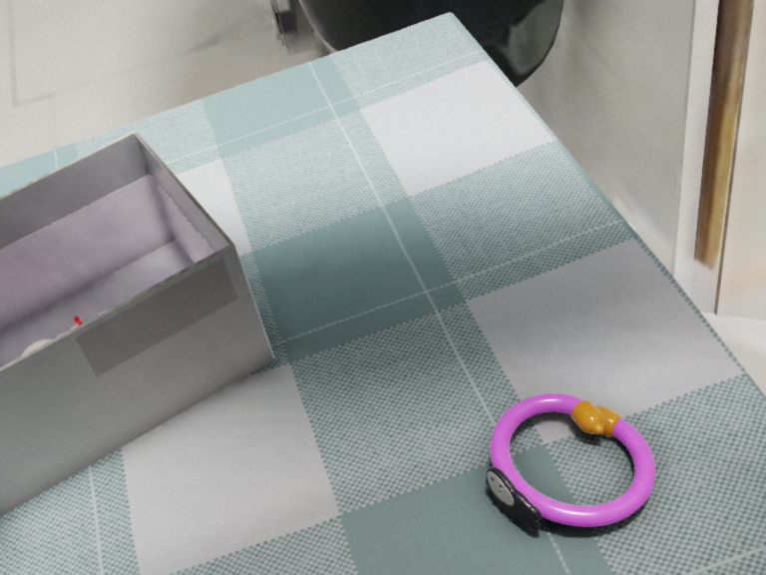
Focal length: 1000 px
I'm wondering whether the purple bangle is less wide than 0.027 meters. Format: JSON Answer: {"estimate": false}
